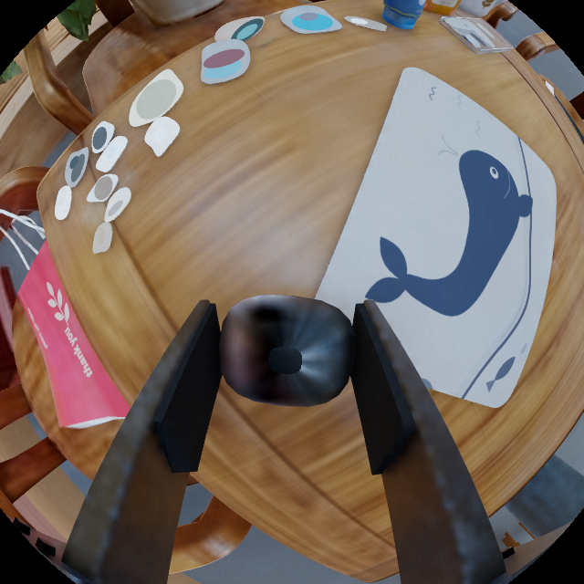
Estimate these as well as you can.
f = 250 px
Operator: Depth ordering question: the blue sticker at (310, 19) in front of the glossy black container at (282, 364) relative to the camera? (yes/no)
Robot: No
Operator: Depth ordering question: pixel (213, 521) in front of pixel (318, 302) relative to the camera? (yes/no)
Robot: No
Operator: Depth ordering question: pixel (453, 253) in front of pixel (263, 372) relative to the camera? (yes/no)
Robot: No
Operator: How far is pixel (213, 521) away from the glossy black container at (282, 364)?
Robot: 33.7 cm
Operator: Find the depth of pixel (546, 178).
Robot: 14.7 cm
Operator: From where this photo was taken, how far away is pixel (516, 254)?
Robot: 15.1 cm
